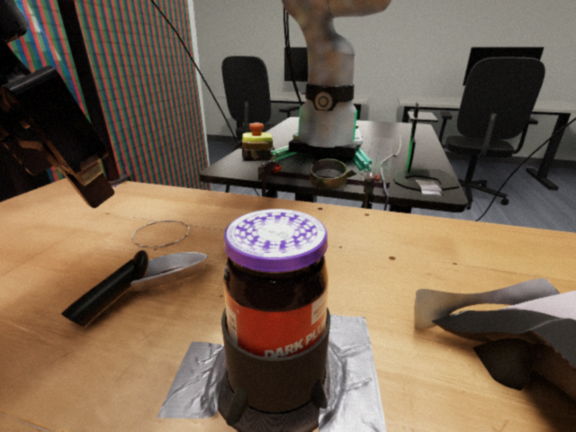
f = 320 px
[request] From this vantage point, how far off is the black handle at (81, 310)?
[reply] 30.1 cm
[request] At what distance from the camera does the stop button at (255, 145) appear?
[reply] 85.3 cm
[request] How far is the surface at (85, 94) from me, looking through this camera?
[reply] 57.8 cm
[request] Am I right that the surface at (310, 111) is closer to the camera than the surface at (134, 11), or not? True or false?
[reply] true
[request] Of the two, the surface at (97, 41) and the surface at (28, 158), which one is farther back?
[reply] the surface at (97, 41)
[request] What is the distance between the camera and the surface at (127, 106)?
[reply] 117.1 cm
